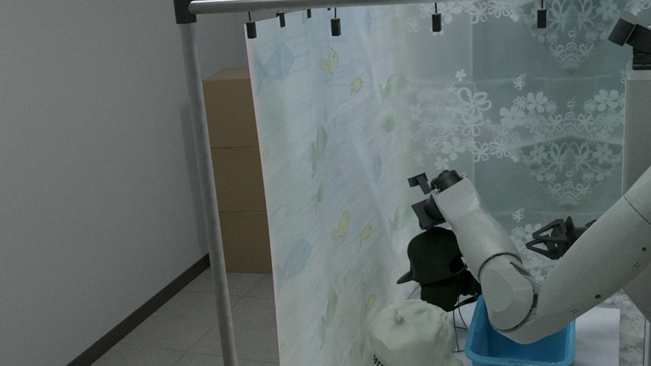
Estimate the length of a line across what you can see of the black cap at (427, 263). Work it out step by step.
Physical size: about 13.2 cm
Endpoints: (417, 234), (434, 281)
Size in pixels = sqrt((434 - 417)^2 + (281 - 234)^2) = 50 px
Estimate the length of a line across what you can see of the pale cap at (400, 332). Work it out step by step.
Physical size: about 14.9 cm
Endpoints: (368, 330), (438, 336)
Size in pixels = sqrt((438 - 368)^2 + (336 - 330)^2) = 70 px
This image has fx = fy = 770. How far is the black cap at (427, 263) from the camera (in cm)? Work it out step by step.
Distance from the camera = focal length * physical size / size in pixels = 770 * 13.2 / 50 = 203.3 cm
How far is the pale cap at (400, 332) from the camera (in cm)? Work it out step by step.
Distance from the camera = focal length * physical size / size in pixels = 770 * 14.9 / 70 = 163.9 cm
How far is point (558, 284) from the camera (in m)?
1.352
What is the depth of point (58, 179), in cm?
333.8
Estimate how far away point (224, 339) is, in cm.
134.0
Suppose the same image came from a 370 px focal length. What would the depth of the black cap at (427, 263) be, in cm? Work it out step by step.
Distance from the camera = focal length * physical size / size in pixels = 370 * 13.2 / 50 = 97.7 cm
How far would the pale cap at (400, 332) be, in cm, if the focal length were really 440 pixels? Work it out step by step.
Distance from the camera = focal length * physical size / size in pixels = 440 * 14.9 / 70 = 93.7 cm
